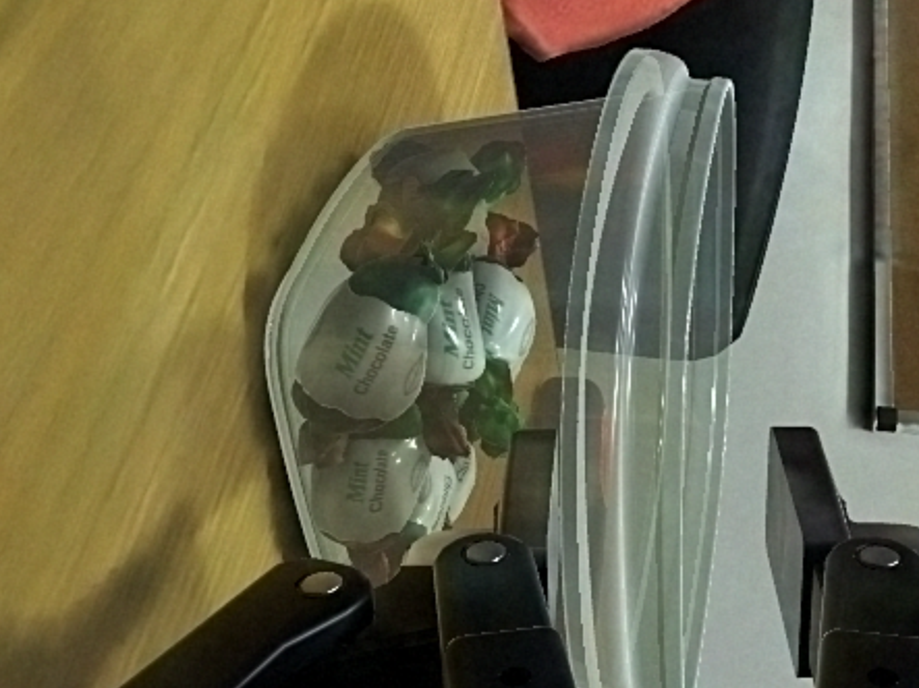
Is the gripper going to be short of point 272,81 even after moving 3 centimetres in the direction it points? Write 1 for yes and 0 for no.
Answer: 1
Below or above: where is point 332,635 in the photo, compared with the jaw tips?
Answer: below
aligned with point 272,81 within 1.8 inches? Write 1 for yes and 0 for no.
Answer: 0
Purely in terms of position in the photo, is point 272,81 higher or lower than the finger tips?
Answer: higher
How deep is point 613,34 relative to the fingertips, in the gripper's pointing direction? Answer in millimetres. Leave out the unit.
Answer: 427
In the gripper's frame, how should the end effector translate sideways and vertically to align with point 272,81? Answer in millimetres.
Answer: 66 to the left; 54 up
